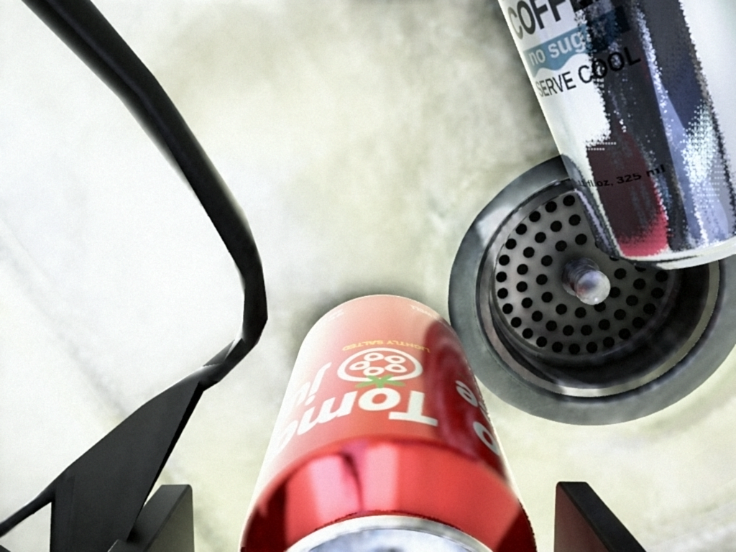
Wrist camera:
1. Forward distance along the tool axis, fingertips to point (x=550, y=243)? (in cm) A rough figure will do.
9 cm
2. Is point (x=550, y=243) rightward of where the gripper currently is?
yes
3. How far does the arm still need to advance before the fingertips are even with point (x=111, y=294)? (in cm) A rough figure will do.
8 cm
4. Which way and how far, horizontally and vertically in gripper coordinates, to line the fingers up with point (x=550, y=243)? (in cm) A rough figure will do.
7 cm to the right, 6 cm up
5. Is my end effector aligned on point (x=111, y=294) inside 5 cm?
no
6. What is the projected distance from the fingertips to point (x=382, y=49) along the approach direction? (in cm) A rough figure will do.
6 cm
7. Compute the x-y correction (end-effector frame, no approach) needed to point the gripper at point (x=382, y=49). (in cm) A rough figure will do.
0 cm to the right, 13 cm up
